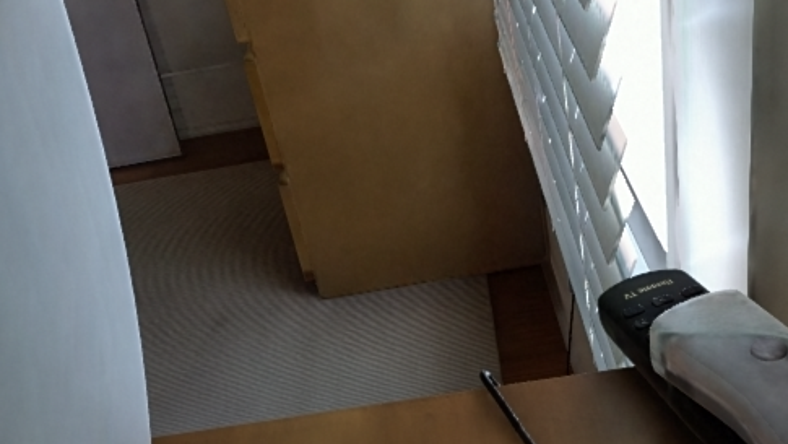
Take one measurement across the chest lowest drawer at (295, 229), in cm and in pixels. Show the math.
True span ~ 20.7 cm
Edges: (280, 174), (310, 279)
Span in the image = sqrt((310 - 280)**2 + (279 - 174)**2) = 109 px
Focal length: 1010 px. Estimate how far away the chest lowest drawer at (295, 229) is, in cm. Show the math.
Distance = focal length * true span / span in the image = 1010 * 20.7 / 109 = 191.8 cm
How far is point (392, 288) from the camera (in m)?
1.90
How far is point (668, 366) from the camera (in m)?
0.41
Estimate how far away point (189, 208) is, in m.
2.28
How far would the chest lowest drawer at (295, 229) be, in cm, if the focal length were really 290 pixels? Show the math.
Distance = focal length * true span / span in the image = 290 * 20.7 / 109 = 55.1 cm
